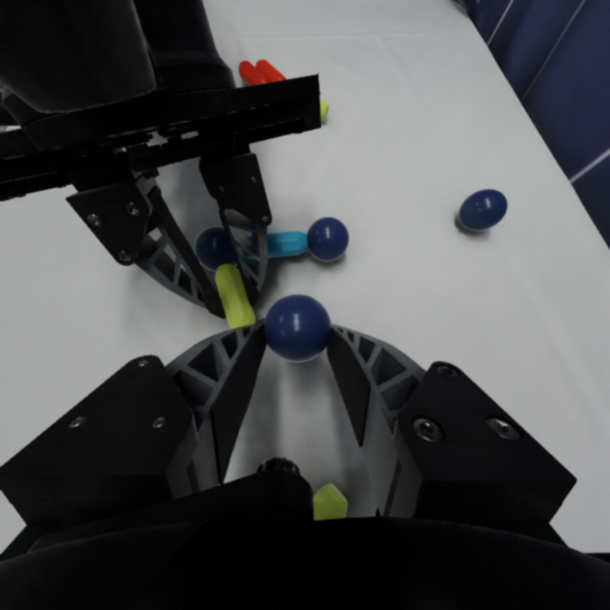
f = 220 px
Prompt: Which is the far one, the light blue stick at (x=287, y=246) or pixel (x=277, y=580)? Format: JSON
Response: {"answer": "light blue stick at (x=287, y=246)"}

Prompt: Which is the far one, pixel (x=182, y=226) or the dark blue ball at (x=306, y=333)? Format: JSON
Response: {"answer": "pixel (x=182, y=226)"}

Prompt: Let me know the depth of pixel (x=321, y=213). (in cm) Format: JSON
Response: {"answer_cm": 21.4}

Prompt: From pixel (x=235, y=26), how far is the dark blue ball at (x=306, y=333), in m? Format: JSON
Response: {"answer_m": 0.476}

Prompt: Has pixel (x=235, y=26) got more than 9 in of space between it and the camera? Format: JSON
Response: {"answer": true}

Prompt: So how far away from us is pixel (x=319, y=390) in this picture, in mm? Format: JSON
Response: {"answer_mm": 160}

